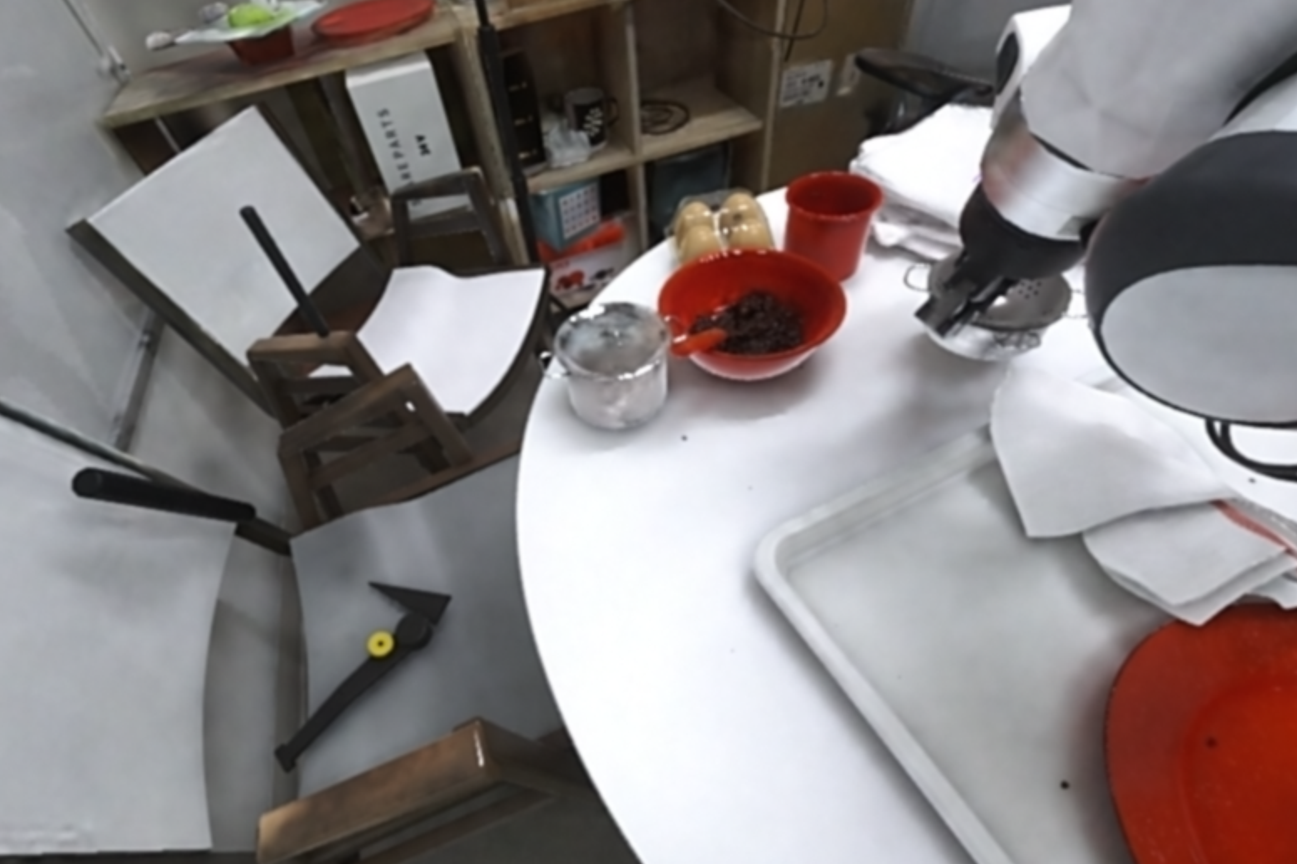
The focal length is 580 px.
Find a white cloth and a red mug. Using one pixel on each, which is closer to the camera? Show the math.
White cloth: pixel (1187, 518), depth ≈ 33.6 cm
Red mug: pixel (840, 228), depth ≈ 54.8 cm
Compare the depths: 33.6 < 54.8
Answer: white cloth
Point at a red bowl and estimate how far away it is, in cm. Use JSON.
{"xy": [762, 268], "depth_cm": 56.7}
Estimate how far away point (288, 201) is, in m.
1.152
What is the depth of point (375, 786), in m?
0.472
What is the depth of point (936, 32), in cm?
117.6
